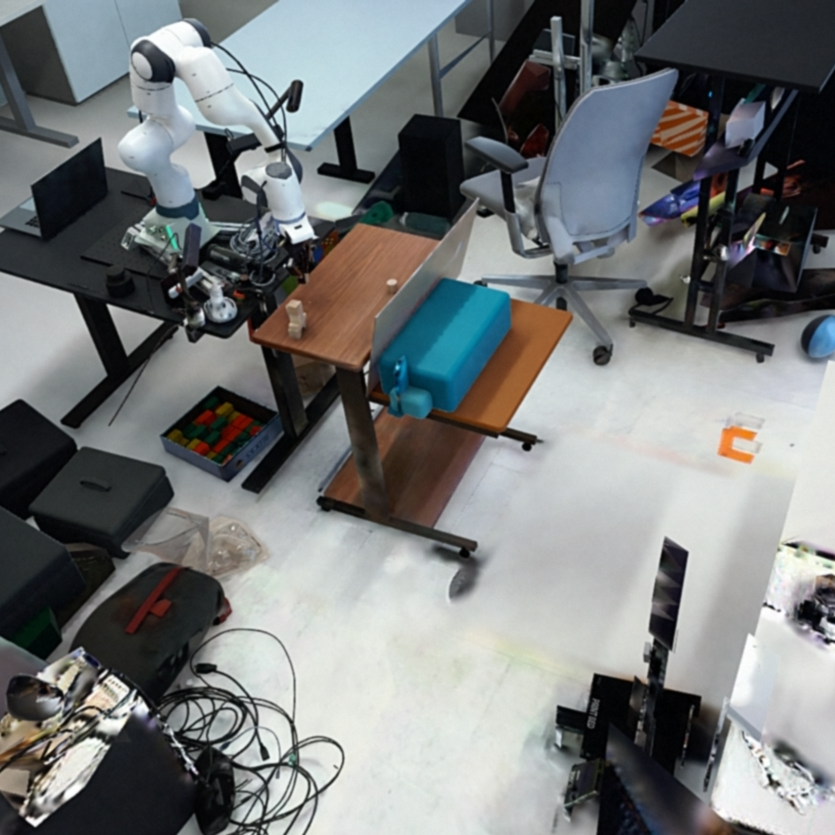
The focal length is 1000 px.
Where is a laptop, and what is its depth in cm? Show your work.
Position in the image: (62, 205)
Endpoints: (11, 230), (104, 161)
Size in pixels = √((104 - 11)² + (230 - 161)²) = 116 px
Physical size ≈ 36.8 cm
Depth = focal length × physical size / size in pixels = 1000 × 36.8 / 116 = 317.2 cm
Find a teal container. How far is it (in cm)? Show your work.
Position in the image: (427, 348)
Endpoints: (405, 324), (479, 374)
Size in pixels = √((479 - 405)² + (374 - 324)²) = 89 px
Physical size ≈ 24.5 cm
Depth = focal length × physical size / size in pixels = 1000 × 24.5 / 89 = 275.3 cm
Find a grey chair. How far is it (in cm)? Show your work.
Position in the image: (600, 185)
Endpoints: (468, 197), (636, 216)
Size in pixels = √((636 - 468)² + (216 - 197)²) = 169 px
Physical size ≈ 59.6 cm
Depth = focal length × physical size / size in pixels = 1000 × 59.6 / 169 = 352.7 cm
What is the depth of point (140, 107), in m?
2.685
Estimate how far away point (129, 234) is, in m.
3.109
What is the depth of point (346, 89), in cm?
358.8
